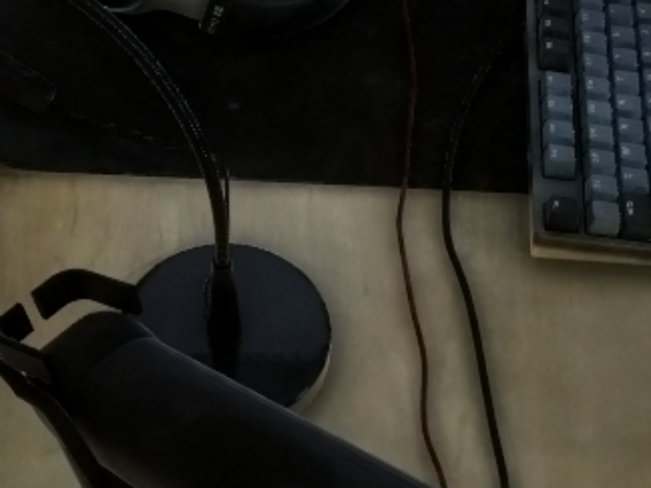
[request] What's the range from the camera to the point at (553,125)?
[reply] The depth is 30.0 inches.
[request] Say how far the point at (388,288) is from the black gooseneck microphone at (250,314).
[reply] roughly 3.5 inches
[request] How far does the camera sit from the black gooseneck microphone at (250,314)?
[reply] Roughly 27.5 inches.
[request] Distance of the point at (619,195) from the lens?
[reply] Depth: 29.5 inches.
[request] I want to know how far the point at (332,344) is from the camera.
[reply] I'd estimate 28.1 inches.
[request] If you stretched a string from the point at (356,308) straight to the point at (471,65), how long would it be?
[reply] About 8.0 inches, straight-line.
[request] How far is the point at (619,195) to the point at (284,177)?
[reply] Roughly 7.9 inches.
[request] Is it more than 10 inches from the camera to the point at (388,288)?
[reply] yes
